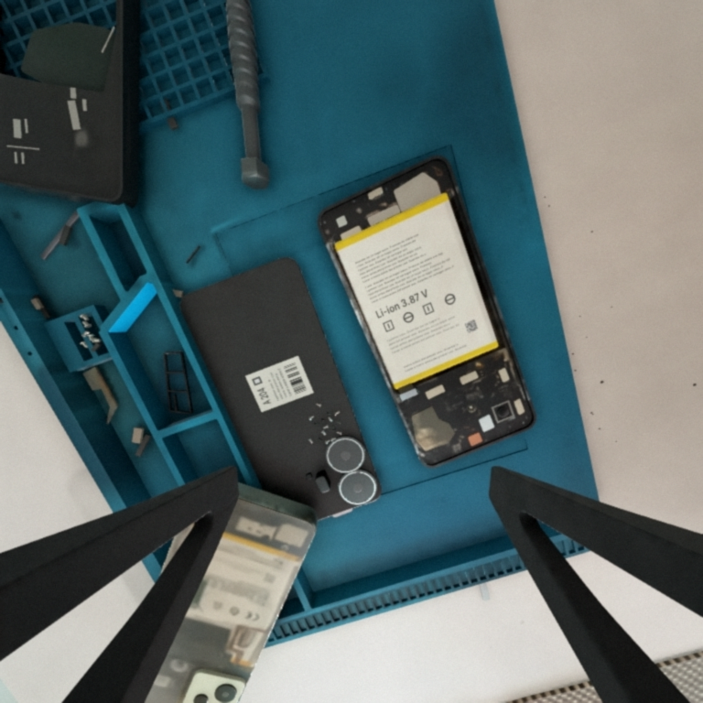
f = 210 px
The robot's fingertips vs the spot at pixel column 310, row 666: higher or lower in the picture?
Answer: higher
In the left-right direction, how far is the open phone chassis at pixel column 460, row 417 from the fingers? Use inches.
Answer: right by 2.4 inches
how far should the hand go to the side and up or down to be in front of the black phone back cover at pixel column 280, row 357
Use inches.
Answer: left by 1.9 inches, up by 1.6 inches
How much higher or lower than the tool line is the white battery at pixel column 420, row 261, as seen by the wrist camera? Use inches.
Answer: up by 3.7 inches
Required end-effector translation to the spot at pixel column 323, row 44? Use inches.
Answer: left by 0.8 inches, up by 7.9 inches, forward by 2.0 inches
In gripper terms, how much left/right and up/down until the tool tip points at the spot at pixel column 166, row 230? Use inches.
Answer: left by 4.3 inches, up by 4.5 inches
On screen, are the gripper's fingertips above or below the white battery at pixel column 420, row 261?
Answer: below
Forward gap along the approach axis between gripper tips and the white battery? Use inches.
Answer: 1.7 inches
